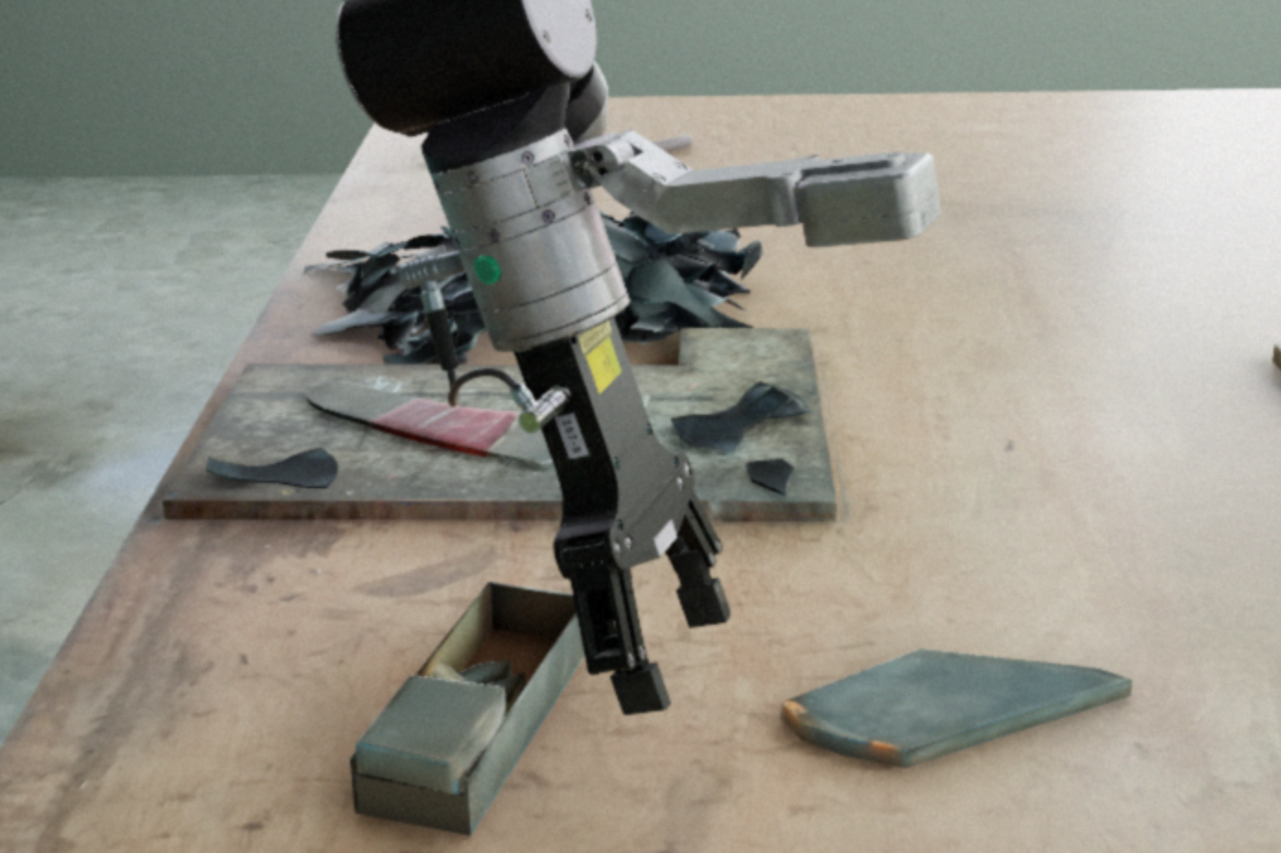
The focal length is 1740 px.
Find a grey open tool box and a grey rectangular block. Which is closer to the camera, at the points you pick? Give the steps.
Grey open tool box: pixel (537, 643), depth ≈ 94.6 cm
Grey rectangular block: pixel (408, 728), depth ≈ 81.0 cm
Compare the depths: 81.0 < 94.6
Closer: grey rectangular block
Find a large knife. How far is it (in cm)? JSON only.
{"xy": [483, 443], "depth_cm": 114.3}
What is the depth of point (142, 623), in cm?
97.8
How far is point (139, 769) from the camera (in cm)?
85.1
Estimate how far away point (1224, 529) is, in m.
1.058
